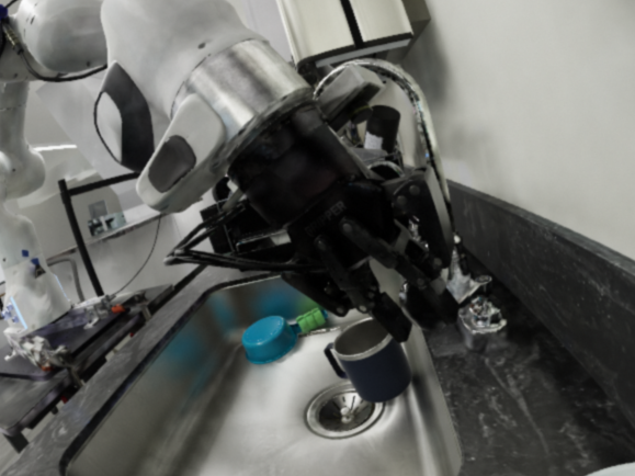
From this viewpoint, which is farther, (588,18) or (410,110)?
(410,110)

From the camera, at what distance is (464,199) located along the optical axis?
1.506ft

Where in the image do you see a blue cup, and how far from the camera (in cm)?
(387, 380), 41.7 cm

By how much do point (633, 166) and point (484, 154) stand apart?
0.818 feet

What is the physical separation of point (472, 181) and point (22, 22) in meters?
0.666

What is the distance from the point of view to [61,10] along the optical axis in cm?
23.9

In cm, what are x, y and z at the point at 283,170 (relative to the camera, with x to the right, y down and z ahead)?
(-1.9, -3.8, 18.4)

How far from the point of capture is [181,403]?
50.4cm

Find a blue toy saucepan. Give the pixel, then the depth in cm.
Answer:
(261, 344), 60.9 cm

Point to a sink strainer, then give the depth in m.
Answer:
(333, 422), 0.451 m

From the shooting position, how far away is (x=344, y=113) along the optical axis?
256mm

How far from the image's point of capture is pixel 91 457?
282 mm

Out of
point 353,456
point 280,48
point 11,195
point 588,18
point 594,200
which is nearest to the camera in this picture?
point 588,18

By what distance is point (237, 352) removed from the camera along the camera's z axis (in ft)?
2.248

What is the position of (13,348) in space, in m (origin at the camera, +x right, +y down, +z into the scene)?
(-0.725, 0.268, 0.537)

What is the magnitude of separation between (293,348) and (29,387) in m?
0.538

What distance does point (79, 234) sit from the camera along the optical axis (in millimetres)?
811

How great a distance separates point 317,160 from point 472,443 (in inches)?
8.41

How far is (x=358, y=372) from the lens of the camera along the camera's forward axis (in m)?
0.420

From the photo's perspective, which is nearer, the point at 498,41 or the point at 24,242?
the point at 498,41
